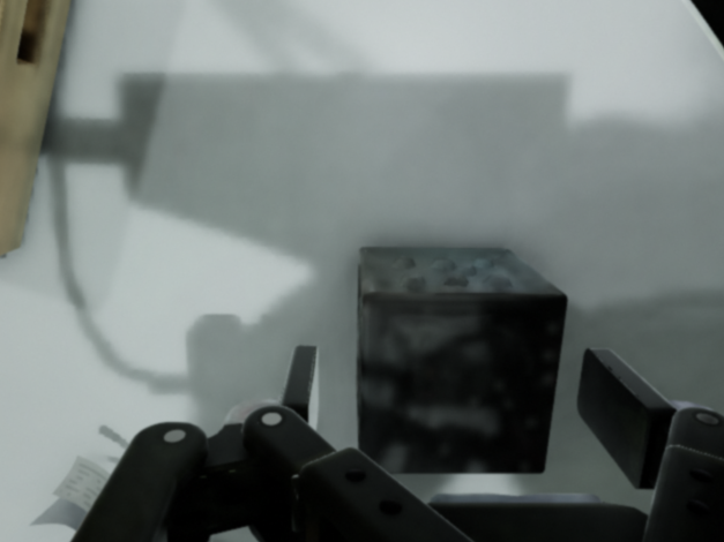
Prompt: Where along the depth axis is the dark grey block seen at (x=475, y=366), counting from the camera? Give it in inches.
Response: about 5.8 in

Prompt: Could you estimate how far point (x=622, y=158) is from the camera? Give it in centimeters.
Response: about 18.7 cm

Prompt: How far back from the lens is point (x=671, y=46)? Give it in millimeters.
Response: about 177 mm

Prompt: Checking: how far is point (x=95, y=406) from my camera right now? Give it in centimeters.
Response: about 20.7 cm

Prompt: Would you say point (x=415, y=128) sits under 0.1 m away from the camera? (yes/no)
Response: no

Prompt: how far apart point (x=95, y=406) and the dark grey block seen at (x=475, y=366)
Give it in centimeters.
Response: about 14.8 cm

